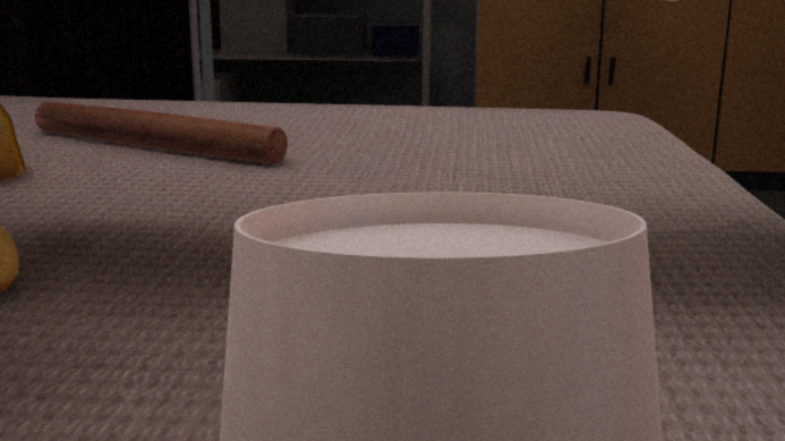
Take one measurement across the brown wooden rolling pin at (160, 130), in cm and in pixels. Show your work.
True span ≈ 2.7 cm
Opposite edges: (159, 148), (163, 113)
Apparent span = √((163 − 159)² + (148 − 113)²) = 35 px
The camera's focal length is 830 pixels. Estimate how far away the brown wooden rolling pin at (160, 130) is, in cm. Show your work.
Depth = focal length × true span / apparent span = 830 × 2.7 / 35 = 64.0 cm
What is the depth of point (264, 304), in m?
0.091
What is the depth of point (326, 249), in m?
0.112
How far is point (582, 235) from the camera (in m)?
0.122
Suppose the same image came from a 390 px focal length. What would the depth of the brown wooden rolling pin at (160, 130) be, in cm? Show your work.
Depth = focal length × true span / apparent span = 390 × 2.7 / 35 = 30.1 cm
